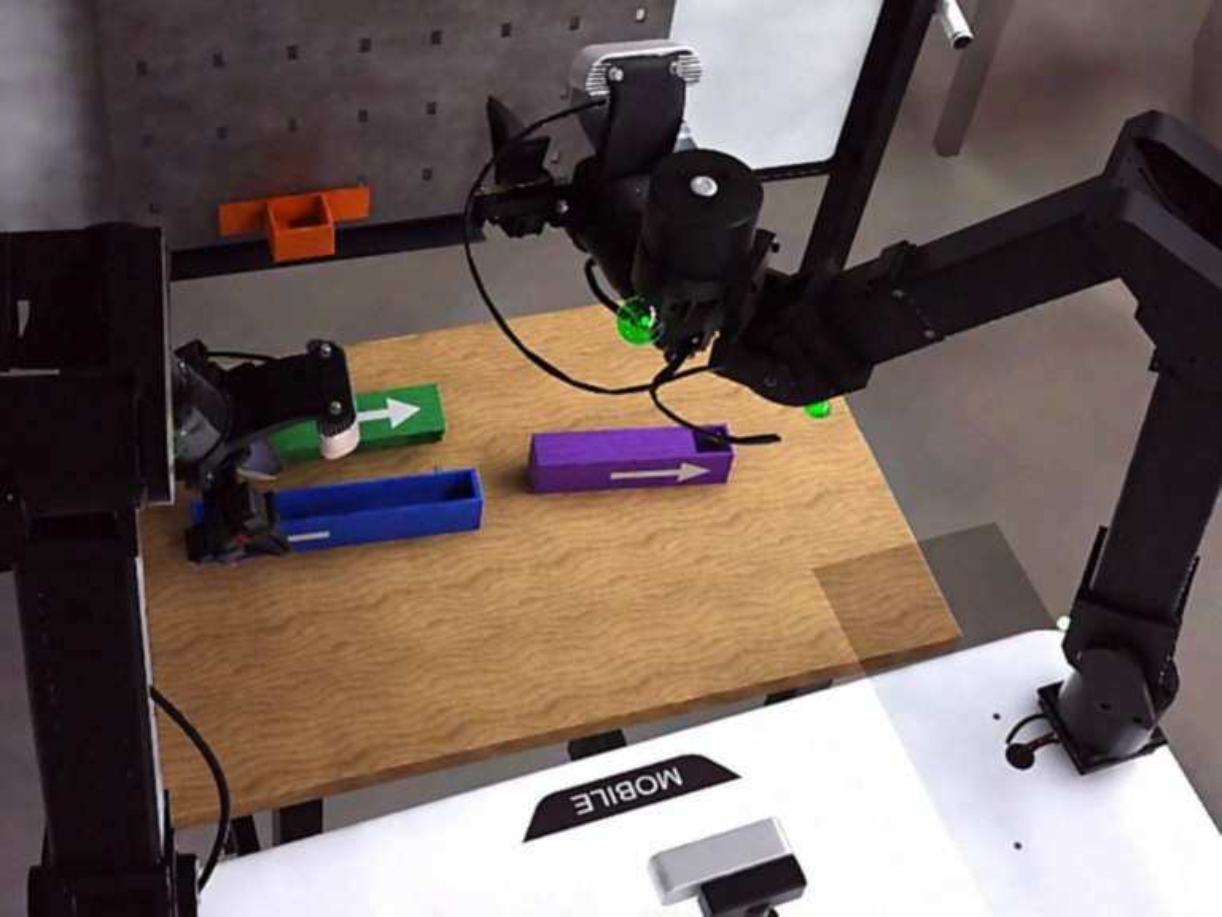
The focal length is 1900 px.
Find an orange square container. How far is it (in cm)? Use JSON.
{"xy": [309, 234], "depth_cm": 137.3}
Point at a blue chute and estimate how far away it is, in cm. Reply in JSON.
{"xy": [412, 513], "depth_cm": 125.5}
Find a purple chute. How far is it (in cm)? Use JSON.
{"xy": [572, 457], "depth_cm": 129.4}
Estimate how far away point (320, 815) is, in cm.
123.3
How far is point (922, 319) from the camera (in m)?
1.003
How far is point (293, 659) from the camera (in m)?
1.210
